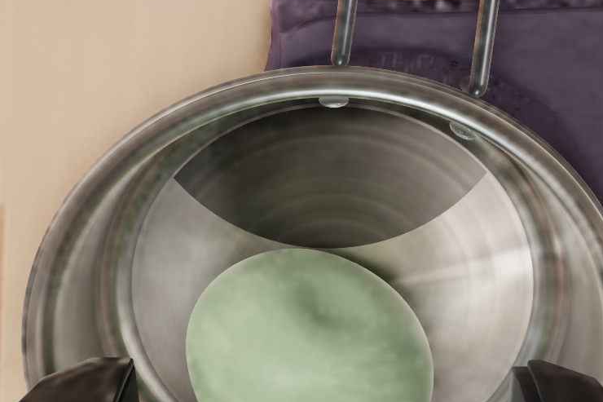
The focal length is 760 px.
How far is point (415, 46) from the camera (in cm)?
13.0
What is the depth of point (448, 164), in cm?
13.9
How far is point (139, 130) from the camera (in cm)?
10.8
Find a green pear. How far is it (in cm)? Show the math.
Pixel: (271, 324)
Endpoints: (196, 398), (420, 323)
Span in pixels = sqrt((420 - 196)**2 + (398 - 323)**2) = 236 px
Real span ~ 3.8 cm
Depth = focal length * real span / span in pixels = 760 * 3.8 / 236 = 12.2 cm
